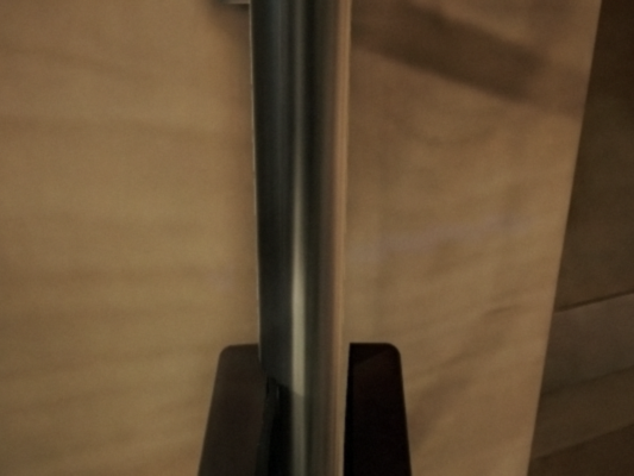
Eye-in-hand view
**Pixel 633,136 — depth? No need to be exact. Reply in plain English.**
It's 0.61m away.

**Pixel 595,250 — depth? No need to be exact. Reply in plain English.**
It's 0.64m away.

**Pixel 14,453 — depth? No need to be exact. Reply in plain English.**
It's 0.10m away.

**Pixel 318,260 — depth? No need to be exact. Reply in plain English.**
It's 0.07m away.

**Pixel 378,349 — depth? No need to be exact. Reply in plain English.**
It's 0.08m away.

